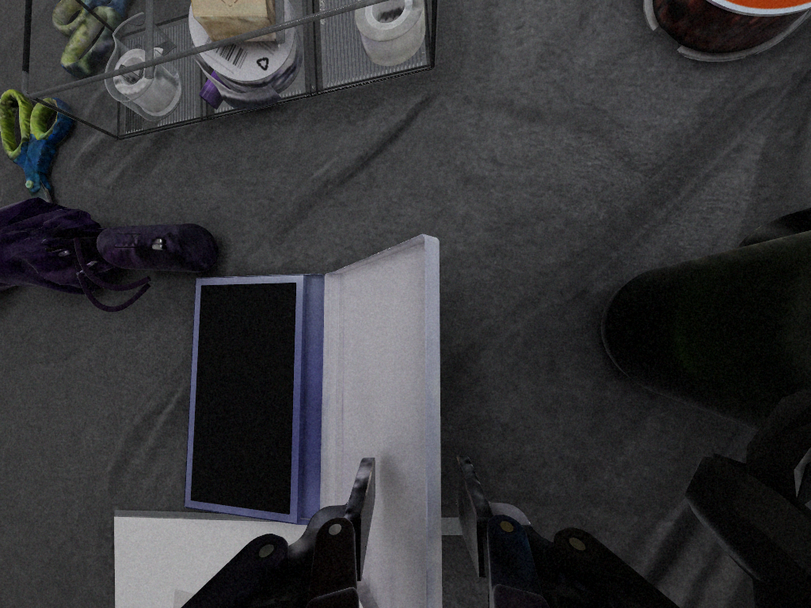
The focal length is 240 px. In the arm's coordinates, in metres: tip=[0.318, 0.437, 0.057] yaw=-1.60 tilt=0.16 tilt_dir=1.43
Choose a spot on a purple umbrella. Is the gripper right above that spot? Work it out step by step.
Purple umbrella: pixel (35, 245)
Spot straight below the gripper: (423, 425)
Gap right in the image ~ -0.293 m
Gap up in the image ~ 0.135 m
Image right, in the arm's axes = (cos(yaw), sin(yaw)) = (cos(-1.60), sin(-1.60)) = (-0.029, -1.000)
Image up, in the arm's axes = (-sin(yaw), cos(yaw)) = (1.000, -0.029)
Move = gap right * image right + gap up * image up = -0.293 * (-0.029, -1.000) + 0.135 * (1.000, -0.029) = (0.143, 0.289) m
Target = tip + move = (0.318, 0.437) + (0.143, 0.289) = (0.461, 0.726) m
Length of the move = sqrt(0.143**2 + 0.289**2) = 0.322 m
Lined up (within 0.02 m)? 0.322 >= 0.02, so no
